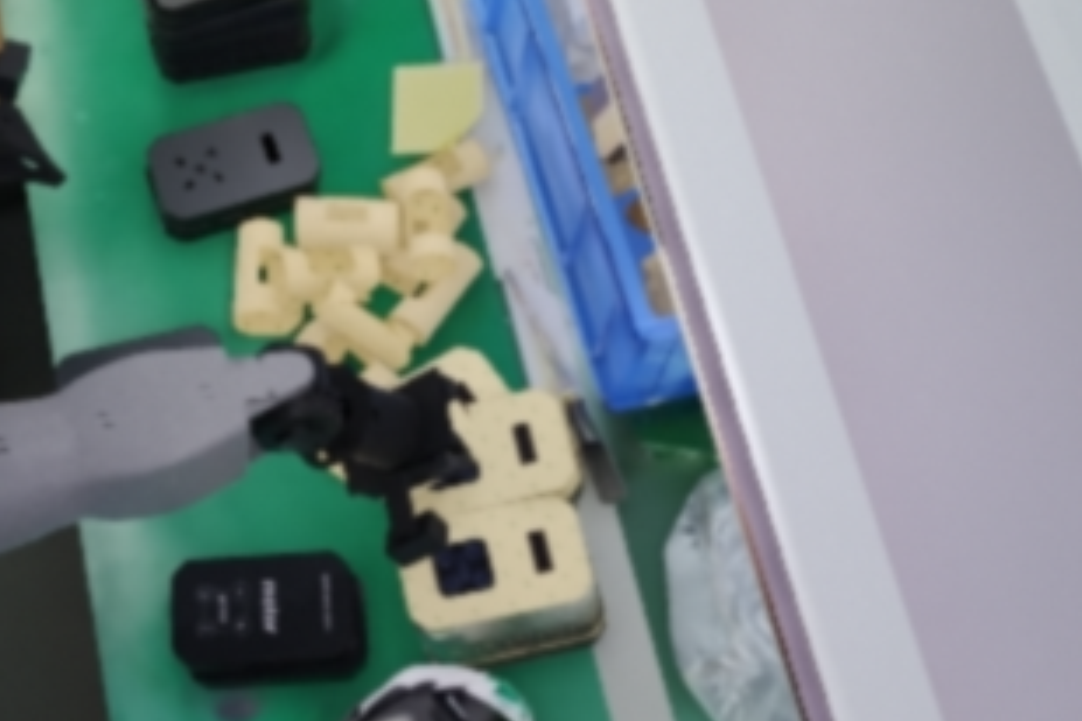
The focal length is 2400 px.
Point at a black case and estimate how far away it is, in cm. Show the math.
Pixel: (264, 141)
Edge pixels: (154, 188), (314, 140)
Span in pixels = √((314 - 154)² + (188 - 140)²) = 167 px
Actual span ≈ 15.0 cm
Distance = focal length · actual span / span in pixels = 2400 · 15.0 / 167 = 215.6 cm
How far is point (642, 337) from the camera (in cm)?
191.3
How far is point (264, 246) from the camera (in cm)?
210.2
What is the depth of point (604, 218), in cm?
196.4
